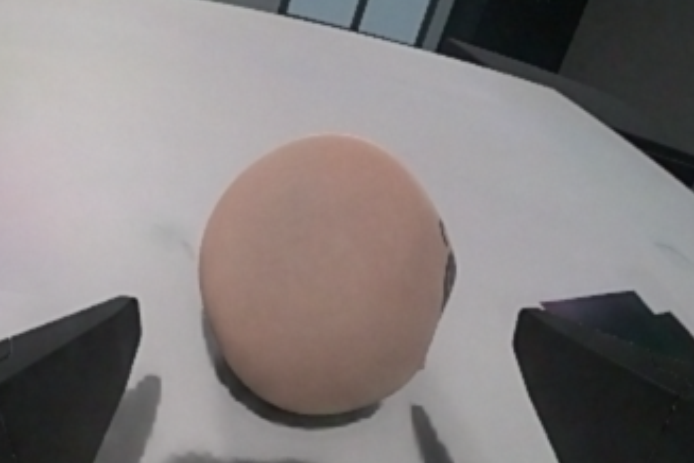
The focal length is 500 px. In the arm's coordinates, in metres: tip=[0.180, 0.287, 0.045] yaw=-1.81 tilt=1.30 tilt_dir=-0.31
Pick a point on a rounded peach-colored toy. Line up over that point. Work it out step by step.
Rounded peach-colored toy: pixel (334, 232)
Spot straight below the gripper: (268, 459)
Error right in the picture ≈ -0.002 m
Error up in the picture ≈ 0.023 m
Picture right, in the arm's axes = (cos(yaw), sin(yaw)) = (cos(-1.81), sin(-1.81)) = (-0.237, -0.972)
Picture up, in the arm's axes = (-sin(yaw), cos(yaw)) = (0.972, -0.237)
Move = error right × picture right + error up × picture up = -0.002 × (-0.237, -0.972) + 0.023 × (0.972, -0.237) = (0.023, -0.004) m
Goal = tip + move = (0.180, 0.287) + (0.023, -0.004) = (0.203, 0.283) m
Distance to move = √(0.023² + (-0.004)²) = 0.023 m
Lined up before moving (within 0.02 m)? 0.023 ≥ 0.02, so no
